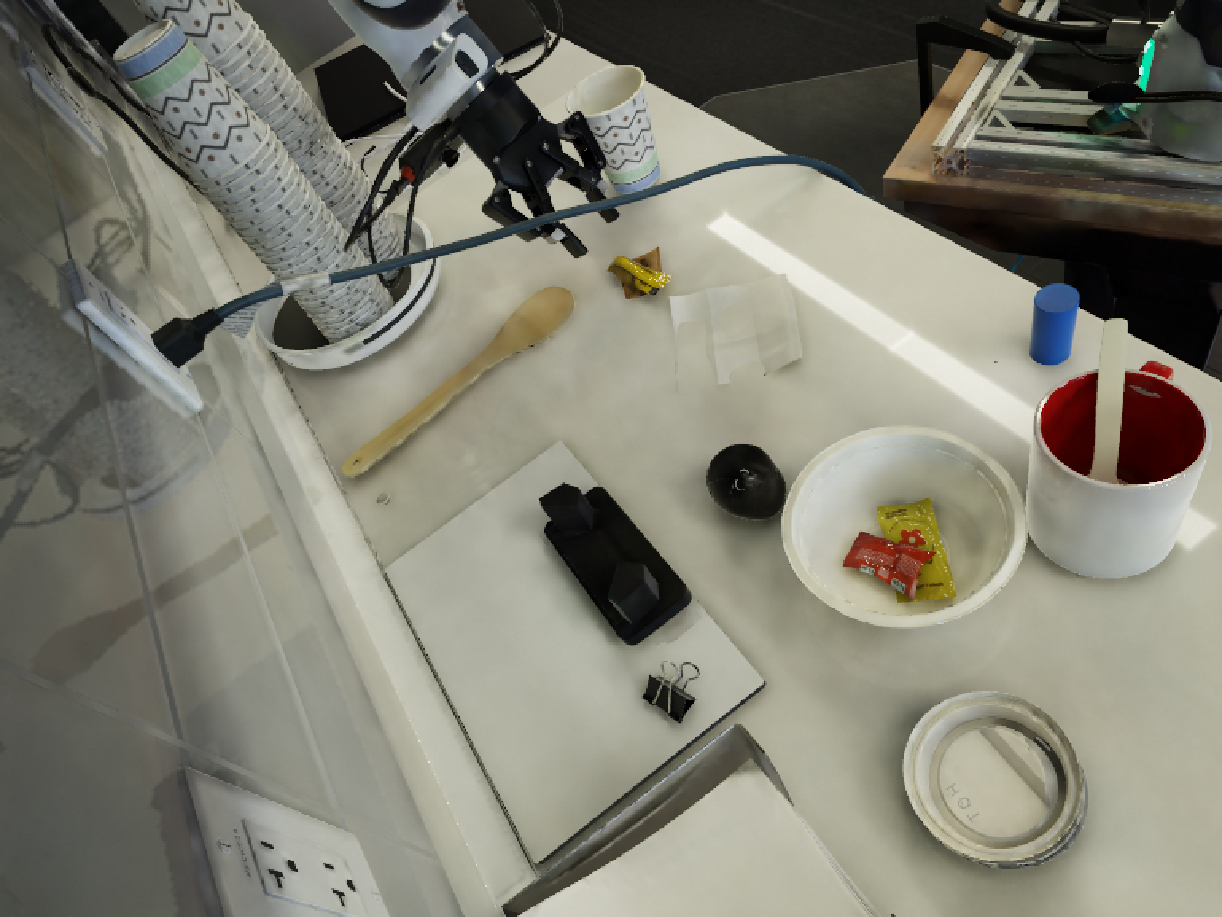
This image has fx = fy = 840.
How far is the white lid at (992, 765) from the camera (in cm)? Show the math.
Real span: about 9.3 cm
Edge pixels: (992, 690), (992, 861)
Apparent span = 861 - 690 = 171 px
Distance from the camera = focal length * real span / apparent span = 840 * 9.3 / 171 = 45.7 cm
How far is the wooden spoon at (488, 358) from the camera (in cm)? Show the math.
Real span: about 29.5 cm
Edge pixels: (351, 477), (569, 290)
Apparent span = sqrt((569 - 351)^2 + (477 - 290)^2) = 287 px
Distance from the camera = focal length * real span / apparent span = 840 * 29.5 / 287 = 86.3 cm
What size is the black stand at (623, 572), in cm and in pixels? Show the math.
Real span: about 13.9 cm
Edge pixels: (558, 485), (663, 625)
Apparent span = sqrt((663 - 558)^2 + (625 - 485)^2) = 175 px
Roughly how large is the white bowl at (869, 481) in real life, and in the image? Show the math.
Real span: about 15.4 cm
Edge pixels: (781, 526), (1027, 526)
Apparent span = 1027 - 781 = 246 px
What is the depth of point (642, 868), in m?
0.444
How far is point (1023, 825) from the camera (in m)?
0.461
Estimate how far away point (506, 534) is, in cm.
72.4
